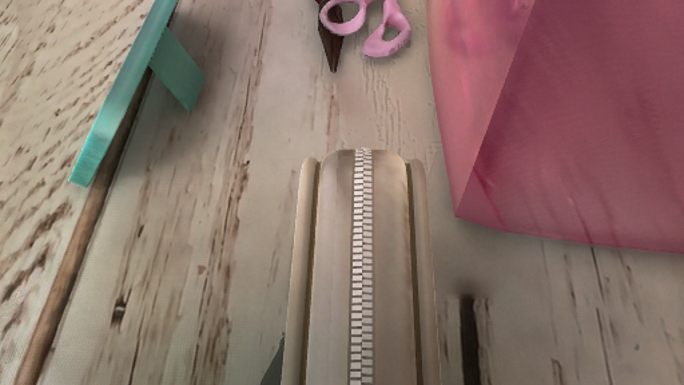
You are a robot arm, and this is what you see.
What is the depth value of point (605,145)?
[A] 214 mm
[B] 100 mm
Answer: A
For the log: distance between point (344,30) and the needle nose pliers at (331,52)?
[A] 38 mm
[B] 18 mm
Answer: B
depth from camera for the phone at (151,39)
[A] 124 mm
[B] 60 mm
[C] 526 mm
[D] 256 mm
Answer: D
what's the real distance the beige zip wallet at (335,333) to point (621,234)
[A] 126 mm
[B] 225 mm
Answer: B
Camera distance of the beige zip wallet at (335,333)?
[A] 84 mm
[B] 273 mm
[C] 152 mm
Answer: A
Which sits in front relative to the camera, the needle nose pliers at (331,52) or point (644,15)?
[A] point (644,15)
[B] the needle nose pliers at (331,52)
Answer: A
distance camera the pink scissors at (382,47)
[A] 663 mm
[B] 336 mm
Answer: B
